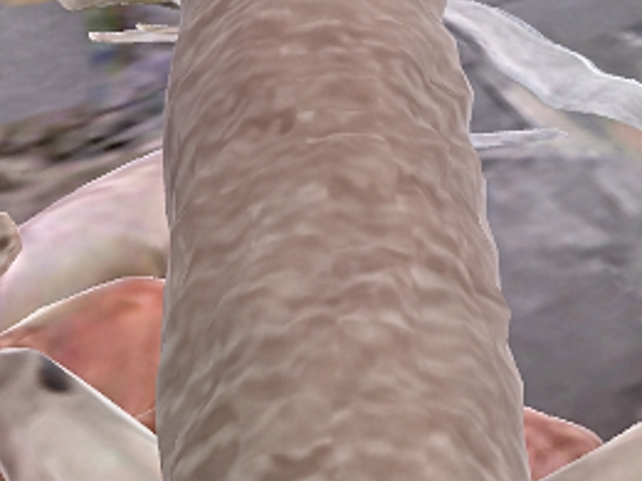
Operator: Please tell me the depth of the pale husk leaf seen at 606,97 as seen from the camera. Roughly is fine.
Robot: Maybe 34 centimeters.
Operator: Tell me: the point at 179,477 or the point at 374,1, which is nearer the camera?
Robot: The point at 179,477 is closer to the camera.
Operator: Give me the depth of the point at 277,410. Roughly is fine.
Robot: Somewhere near 11 centimeters.
Operator: I'm wondering how far the point at 191,119 is from the pale husk leaf seen at 606,97. Roughly is fine.
Robot: I'd say 22 centimeters.
Operator: What's the depth of the point at 191,119 in this frame? Roughly is fine.
Robot: Roughly 14 centimeters from the viewpoint.
Operator: what depth is the point at 8,242 at
Roughly is fine.
Robot: That's 28 centimeters.
Operator: How far apart are the point at 470,398 and the point at 211,23 in real space, point to point? Roughly is fine.
Robot: Estimated: 5 centimeters.
